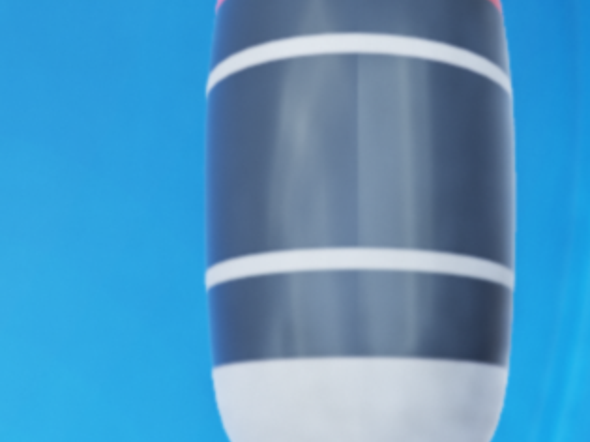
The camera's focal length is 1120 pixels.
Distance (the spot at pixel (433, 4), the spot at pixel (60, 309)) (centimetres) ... 13.5
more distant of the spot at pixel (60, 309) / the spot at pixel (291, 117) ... spot at pixel (60, 309)
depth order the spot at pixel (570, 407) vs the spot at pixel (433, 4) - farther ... spot at pixel (570, 407)
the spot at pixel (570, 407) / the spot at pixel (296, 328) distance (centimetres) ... 14.4
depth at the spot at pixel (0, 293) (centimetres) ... 21.6
